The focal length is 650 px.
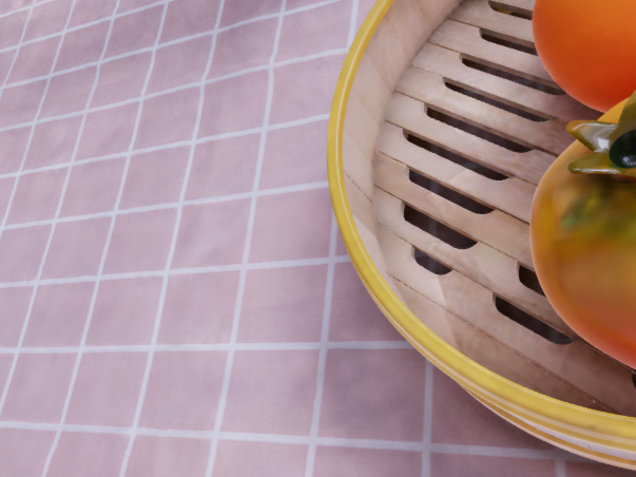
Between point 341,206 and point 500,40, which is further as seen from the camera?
point 500,40

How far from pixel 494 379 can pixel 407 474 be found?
8.3 cm

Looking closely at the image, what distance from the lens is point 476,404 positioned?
247 mm

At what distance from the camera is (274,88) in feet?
1.17

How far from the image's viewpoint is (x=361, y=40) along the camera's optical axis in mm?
251

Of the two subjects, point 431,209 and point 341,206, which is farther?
point 431,209

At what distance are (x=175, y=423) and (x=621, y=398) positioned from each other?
0.19 meters

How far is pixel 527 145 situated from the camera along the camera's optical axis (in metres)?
0.25

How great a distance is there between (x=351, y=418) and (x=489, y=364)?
0.07m

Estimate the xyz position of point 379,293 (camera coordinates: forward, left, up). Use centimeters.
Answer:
(20.7, -1.9, -1.7)

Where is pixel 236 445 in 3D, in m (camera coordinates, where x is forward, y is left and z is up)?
(0.282, 0.034, -0.088)

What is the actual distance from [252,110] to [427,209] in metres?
0.14

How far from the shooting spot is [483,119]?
0.26m

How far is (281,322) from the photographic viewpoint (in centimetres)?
29.8

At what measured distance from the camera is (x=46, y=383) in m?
0.35

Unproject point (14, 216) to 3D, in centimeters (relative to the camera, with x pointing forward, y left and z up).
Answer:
(41.5, 19.3, 1.4)

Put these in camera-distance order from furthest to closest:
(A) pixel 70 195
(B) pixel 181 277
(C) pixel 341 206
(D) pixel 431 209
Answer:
(A) pixel 70 195
(B) pixel 181 277
(D) pixel 431 209
(C) pixel 341 206

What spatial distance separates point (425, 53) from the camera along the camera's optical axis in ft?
0.94

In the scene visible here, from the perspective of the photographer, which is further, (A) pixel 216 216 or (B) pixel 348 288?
(A) pixel 216 216

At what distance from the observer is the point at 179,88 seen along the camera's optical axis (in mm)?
388

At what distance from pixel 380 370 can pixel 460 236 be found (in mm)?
65

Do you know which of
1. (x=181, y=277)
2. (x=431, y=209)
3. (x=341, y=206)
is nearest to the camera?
(x=341, y=206)

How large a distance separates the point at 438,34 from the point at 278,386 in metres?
0.17
